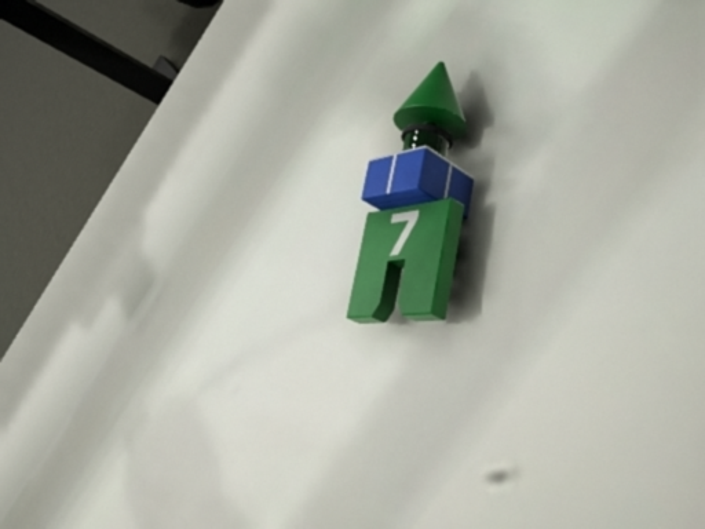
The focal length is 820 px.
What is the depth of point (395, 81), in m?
0.275
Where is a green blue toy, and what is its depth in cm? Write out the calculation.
Location: (409, 239)
Opposite edges: (363, 186), (469, 204)
Span in the image = √((469 - 363)² + (204 - 186)²) = 108 px
Actual span ≈ 3.0 cm
Distance from the camera = focal length · actual span / span in the image = 820 · 3.0 / 108 = 22.8 cm
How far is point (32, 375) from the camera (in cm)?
40.2
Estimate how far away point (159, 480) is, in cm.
29.2
